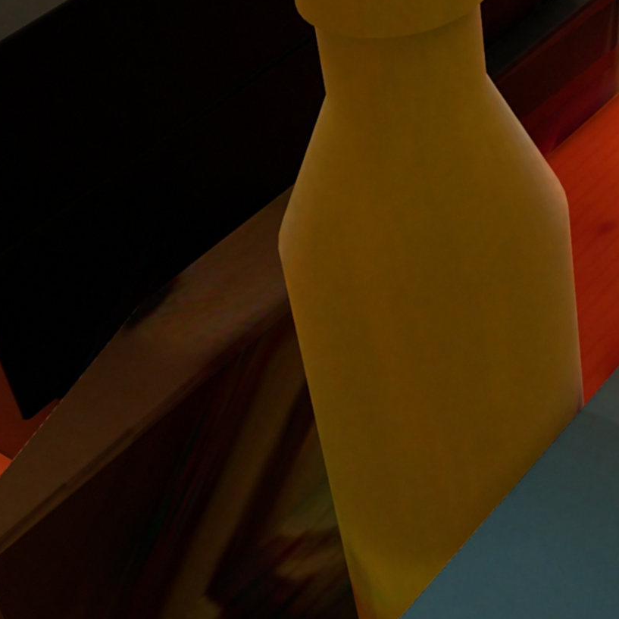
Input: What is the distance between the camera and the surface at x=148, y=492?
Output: 10.7 inches
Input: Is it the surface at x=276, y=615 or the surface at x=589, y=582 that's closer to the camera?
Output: the surface at x=589, y=582
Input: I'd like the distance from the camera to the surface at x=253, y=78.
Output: 12.3 inches
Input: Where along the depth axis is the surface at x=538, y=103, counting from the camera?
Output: 15.0 inches
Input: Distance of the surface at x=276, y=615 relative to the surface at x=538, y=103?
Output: 6.2 inches
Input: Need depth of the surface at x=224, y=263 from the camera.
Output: 11.7 inches
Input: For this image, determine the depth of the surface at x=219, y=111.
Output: 12.1 inches
